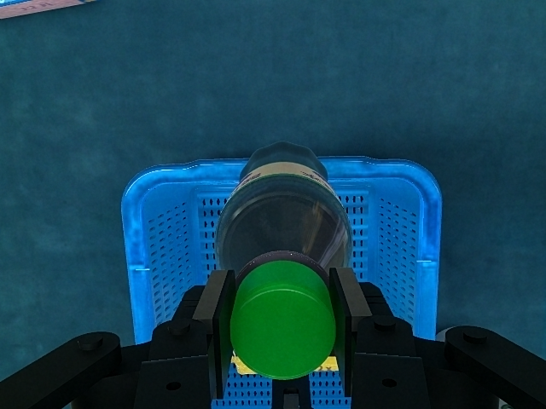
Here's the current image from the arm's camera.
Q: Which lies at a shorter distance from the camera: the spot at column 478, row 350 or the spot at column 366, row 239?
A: The spot at column 478, row 350 is the nearer one.
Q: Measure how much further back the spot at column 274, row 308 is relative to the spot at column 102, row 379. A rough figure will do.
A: 3 cm more distance.
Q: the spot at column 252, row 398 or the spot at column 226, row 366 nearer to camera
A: the spot at column 226, row 366
